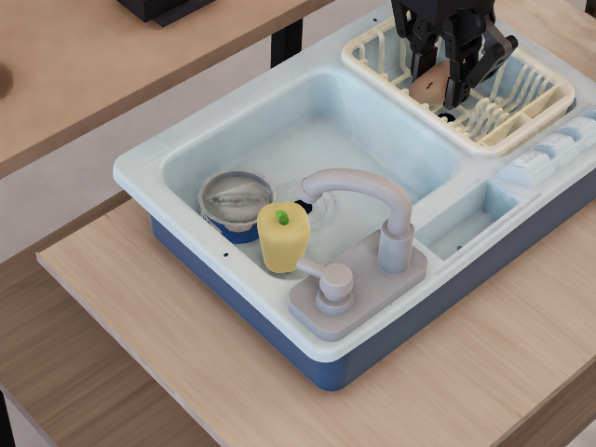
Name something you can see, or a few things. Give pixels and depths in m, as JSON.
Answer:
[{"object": "yellow bell pepper", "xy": [291, 244], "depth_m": 1.008}, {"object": "yellow dish rack", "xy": [515, 126], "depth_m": 1.114}]

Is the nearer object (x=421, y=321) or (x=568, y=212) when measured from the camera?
(x=421, y=321)

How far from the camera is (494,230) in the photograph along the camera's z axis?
101.3 cm

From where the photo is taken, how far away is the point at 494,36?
1066 mm

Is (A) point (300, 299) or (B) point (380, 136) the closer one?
(A) point (300, 299)

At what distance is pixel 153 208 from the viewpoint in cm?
102.0

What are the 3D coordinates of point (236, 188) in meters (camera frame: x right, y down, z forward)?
(-0.053, -0.030, 1.081)

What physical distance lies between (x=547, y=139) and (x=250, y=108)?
0.25 m

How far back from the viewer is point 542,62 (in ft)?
3.78

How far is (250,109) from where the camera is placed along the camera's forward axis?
1100 mm

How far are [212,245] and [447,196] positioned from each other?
0.647 ft

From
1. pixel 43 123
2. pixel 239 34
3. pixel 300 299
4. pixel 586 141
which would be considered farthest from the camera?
pixel 239 34

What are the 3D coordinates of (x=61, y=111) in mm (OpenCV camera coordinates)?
(-228, -108, 1228)

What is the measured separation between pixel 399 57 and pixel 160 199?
31.3 cm

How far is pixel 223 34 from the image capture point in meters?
1.31

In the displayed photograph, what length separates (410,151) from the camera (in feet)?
3.65

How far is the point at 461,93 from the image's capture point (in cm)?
113.4

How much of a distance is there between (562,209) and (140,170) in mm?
365
